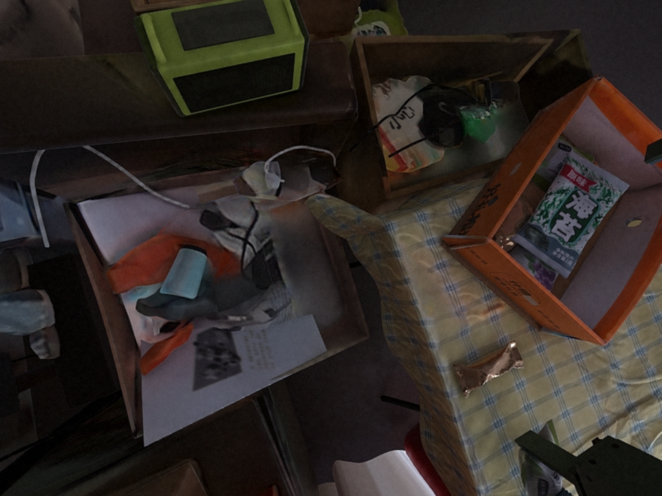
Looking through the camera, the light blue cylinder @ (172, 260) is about 45.9cm away.
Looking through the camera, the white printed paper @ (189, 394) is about 42.2cm away.
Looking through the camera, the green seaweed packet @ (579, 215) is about 36.4cm away.
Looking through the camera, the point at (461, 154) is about 59.9cm away.
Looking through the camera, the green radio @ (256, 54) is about 29.1cm away.
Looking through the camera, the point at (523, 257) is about 37.1cm away.
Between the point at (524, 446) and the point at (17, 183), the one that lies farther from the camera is the point at (17, 183).
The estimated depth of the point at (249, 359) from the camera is 45.9cm.
